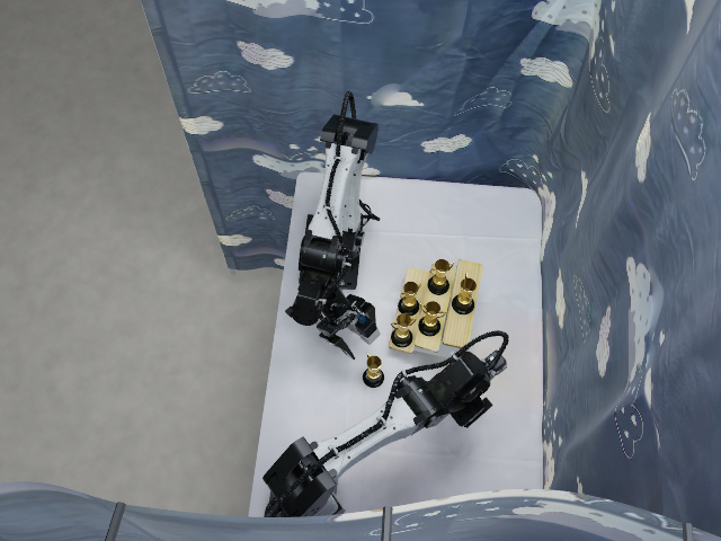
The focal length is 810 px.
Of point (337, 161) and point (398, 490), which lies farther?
point (398, 490)

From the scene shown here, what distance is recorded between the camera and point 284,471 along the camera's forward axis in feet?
4.131

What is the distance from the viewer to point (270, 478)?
1281mm

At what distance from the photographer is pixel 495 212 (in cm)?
197.4

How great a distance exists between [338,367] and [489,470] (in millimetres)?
391

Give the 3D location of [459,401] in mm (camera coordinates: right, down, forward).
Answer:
(175, 233, 1440)

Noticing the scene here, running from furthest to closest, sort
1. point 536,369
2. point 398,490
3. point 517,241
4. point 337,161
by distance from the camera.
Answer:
1. point 517,241
2. point 536,369
3. point 398,490
4. point 337,161

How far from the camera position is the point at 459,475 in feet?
5.550

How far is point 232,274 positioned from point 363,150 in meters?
1.271

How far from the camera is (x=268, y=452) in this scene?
1713mm

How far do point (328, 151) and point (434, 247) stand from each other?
0.487 metres

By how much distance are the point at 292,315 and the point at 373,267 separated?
1.292ft

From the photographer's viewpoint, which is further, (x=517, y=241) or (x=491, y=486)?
(x=517, y=241)

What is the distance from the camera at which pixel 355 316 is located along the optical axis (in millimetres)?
1597

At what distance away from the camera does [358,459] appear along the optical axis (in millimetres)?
1280

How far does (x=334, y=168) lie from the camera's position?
1.526 metres

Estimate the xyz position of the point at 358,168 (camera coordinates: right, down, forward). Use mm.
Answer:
(-3, -206, 1640)
